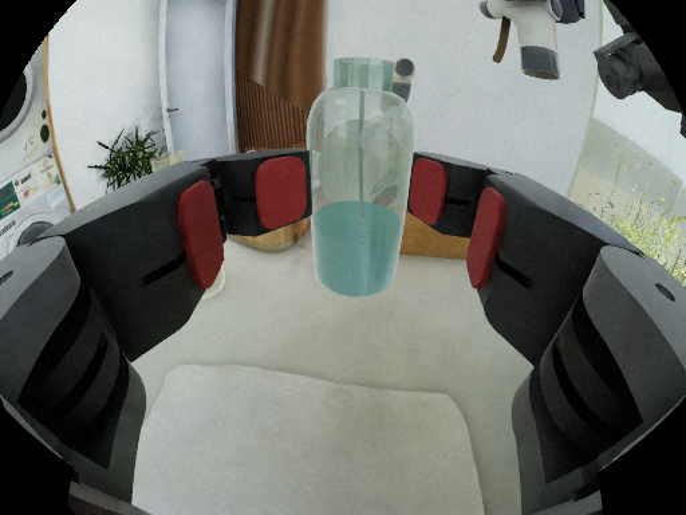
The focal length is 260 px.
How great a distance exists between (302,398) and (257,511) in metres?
0.095

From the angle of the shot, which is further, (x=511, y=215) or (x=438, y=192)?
(x=438, y=192)

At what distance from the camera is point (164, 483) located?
96 millimetres

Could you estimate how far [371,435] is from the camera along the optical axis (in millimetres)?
151

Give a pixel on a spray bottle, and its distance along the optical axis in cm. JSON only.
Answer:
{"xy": [363, 161], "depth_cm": 11.3}

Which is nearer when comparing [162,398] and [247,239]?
[162,398]

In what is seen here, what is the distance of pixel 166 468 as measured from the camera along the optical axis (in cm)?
10.6

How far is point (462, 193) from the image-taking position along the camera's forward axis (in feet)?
0.379

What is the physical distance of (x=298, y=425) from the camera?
15.4 centimetres

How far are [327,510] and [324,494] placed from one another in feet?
0.040

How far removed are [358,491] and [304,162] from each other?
204mm

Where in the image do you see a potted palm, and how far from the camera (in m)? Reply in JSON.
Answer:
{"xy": [115, 169], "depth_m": 1.154}

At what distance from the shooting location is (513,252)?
6.0 cm

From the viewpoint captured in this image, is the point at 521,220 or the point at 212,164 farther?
the point at 212,164

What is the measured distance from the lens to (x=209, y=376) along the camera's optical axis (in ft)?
0.581

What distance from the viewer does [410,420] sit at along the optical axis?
0.160 m

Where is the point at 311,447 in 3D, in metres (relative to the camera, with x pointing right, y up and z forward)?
(-0.022, -0.131, 0.142)

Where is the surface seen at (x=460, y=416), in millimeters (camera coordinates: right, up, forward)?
(92, -125, 159)

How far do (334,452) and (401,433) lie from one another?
0.164 ft
